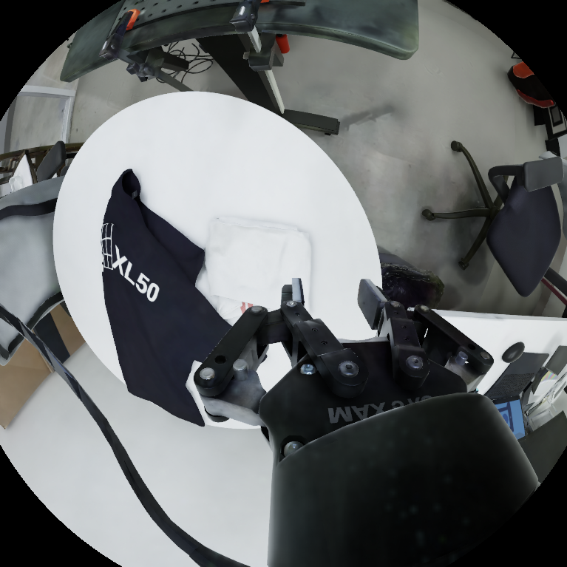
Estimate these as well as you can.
Prompt: Check whether the surface at [185, 478] lies at a greater depth than the surface at [216, 450]. True or false?
Response: False

Prompt: What is the direct line distance between the black shirt at [166, 307] and the desk chair at [515, 246]?
Response: Approximately 43.0 inches

Prompt: Find the distance between the surface at [52, 187] and the surface at [448, 268].
Response: Approximately 70.8 inches

Prompt: So how far away from us is the desk chair at [515, 246] in this picture?
Response: Approximately 19.3 inches

Prompt: The black shirt at [166, 307] — depth?
Response: Approximately 16.7 inches

